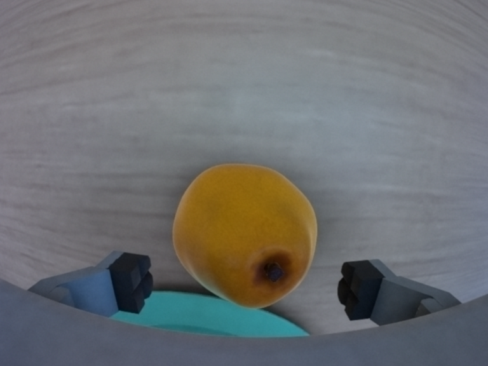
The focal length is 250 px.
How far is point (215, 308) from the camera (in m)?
0.15
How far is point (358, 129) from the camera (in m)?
0.14
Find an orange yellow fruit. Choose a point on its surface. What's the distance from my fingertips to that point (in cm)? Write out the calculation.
Where the fingertips would meet: pixel (245, 276), depth ~ 8.9 cm
Orange yellow fruit: pixel (250, 227), depth ~ 7.7 cm
Forward = object depth - fingertip depth = 7.7 - 8.9 = -1.2 cm
Right of the fingertips ~ 0.1 cm
Down from the fingertips ~ -2.2 cm
Distance = sqrt(forward**2 + right**2 + down**2) = sqrt((-1.2)**2 + 0.1**2 + (-2.2)**2) = 2.5 cm
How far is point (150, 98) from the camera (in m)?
0.14
